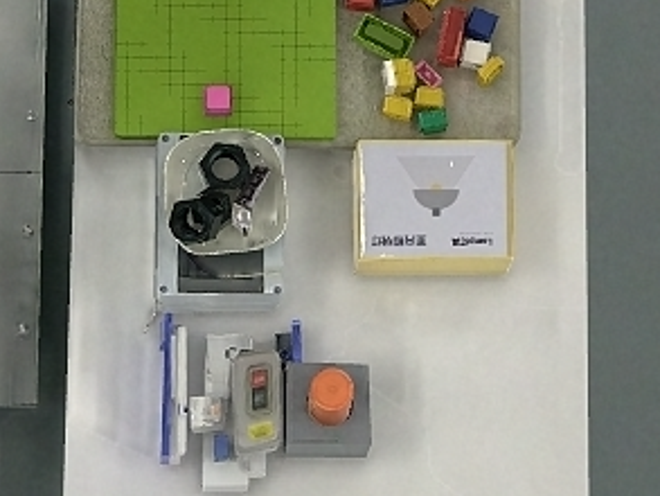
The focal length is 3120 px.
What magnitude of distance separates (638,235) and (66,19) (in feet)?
2.834

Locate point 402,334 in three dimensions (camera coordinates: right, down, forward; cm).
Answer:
(8.3, 10.0, 359.4)

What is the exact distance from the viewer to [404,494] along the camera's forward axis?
3.546 m

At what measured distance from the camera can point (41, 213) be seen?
4.295m

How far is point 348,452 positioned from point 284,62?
0.460 meters

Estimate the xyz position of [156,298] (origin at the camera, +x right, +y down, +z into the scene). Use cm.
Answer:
(-19.6, 5.7, 353.3)

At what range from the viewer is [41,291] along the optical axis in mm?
4318

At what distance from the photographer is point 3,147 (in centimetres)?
430.5

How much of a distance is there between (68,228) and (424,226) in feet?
3.033

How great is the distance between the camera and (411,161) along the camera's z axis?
11.702 ft

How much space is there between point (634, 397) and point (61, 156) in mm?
865

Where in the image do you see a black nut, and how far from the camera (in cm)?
[181, 231], 347.5 cm

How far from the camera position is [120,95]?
11.771 ft

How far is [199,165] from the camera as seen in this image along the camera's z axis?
351.4 cm

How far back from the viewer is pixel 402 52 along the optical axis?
362.6 cm
